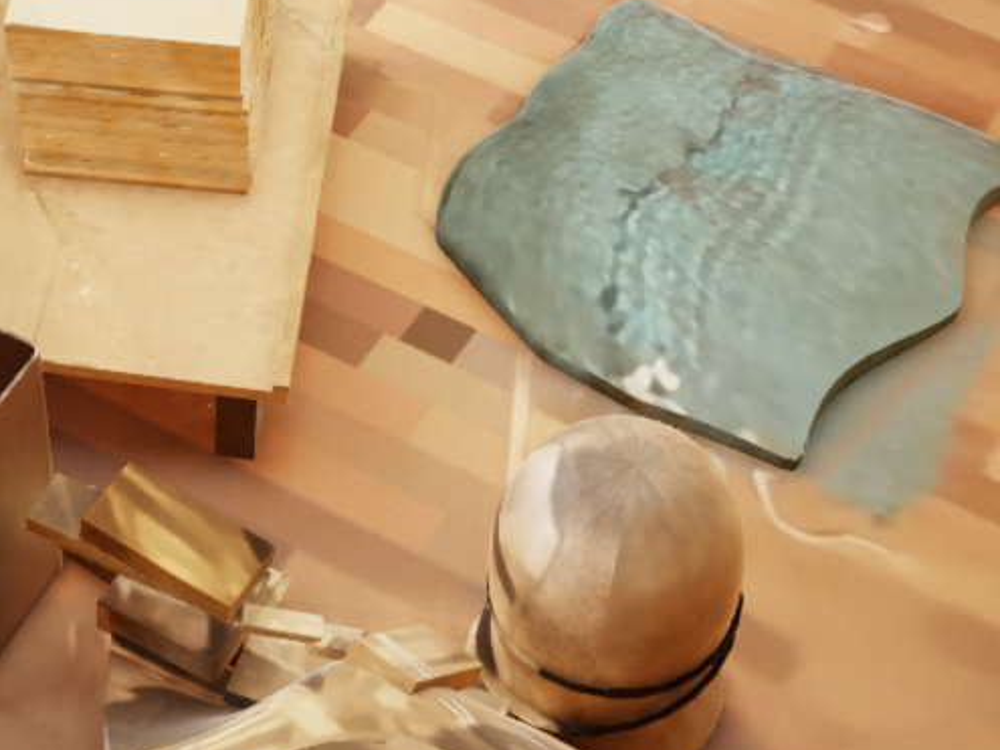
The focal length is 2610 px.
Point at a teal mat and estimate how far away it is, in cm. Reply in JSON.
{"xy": [689, 189], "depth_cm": 298.4}
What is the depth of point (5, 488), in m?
2.417
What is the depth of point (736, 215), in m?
2.966
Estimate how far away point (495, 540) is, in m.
2.405
